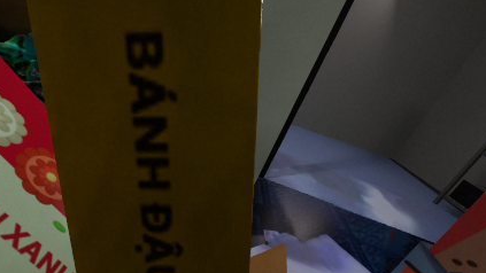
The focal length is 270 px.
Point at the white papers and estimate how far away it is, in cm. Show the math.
Pixel: (333, 256)
Edge pixels: (264, 229), (368, 270)
Span in pixels = sqrt((368 - 264)^2 + (270 - 229)^2) = 112 px
Actual span: about 46.9 cm
Distance from the camera = focal length * actual span / span in pixels = 270 * 46.9 / 112 = 113.1 cm
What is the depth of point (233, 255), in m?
0.075
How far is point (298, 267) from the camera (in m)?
1.008
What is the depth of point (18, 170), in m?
0.165
